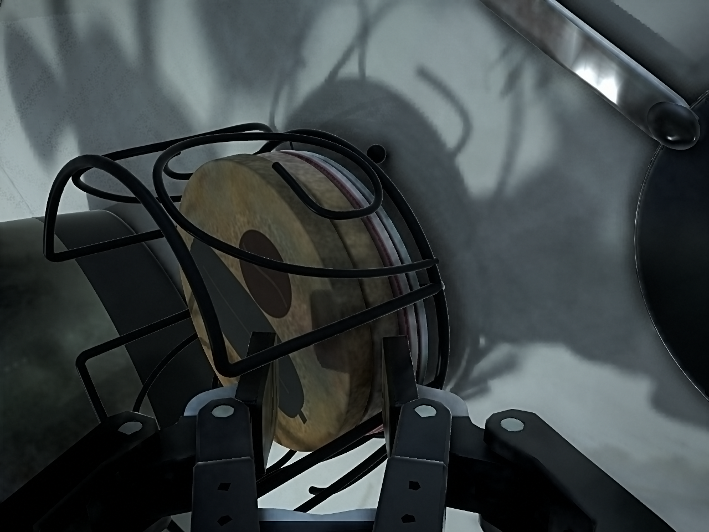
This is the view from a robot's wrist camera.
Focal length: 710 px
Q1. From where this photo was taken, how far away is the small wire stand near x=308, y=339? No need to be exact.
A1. Approximately 0.18 meters

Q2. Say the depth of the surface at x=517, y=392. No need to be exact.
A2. Approximately 0.21 meters

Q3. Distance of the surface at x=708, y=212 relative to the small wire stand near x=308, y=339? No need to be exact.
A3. Approximately 0.09 meters

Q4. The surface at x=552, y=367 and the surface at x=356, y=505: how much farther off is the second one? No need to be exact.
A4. Approximately 0.10 meters

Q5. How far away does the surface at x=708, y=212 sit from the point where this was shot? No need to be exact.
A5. Approximately 0.15 meters

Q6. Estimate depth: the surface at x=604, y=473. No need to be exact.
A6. Approximately 0.14 meters

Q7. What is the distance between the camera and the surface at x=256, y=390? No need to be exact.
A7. Approximately 0.17 meters

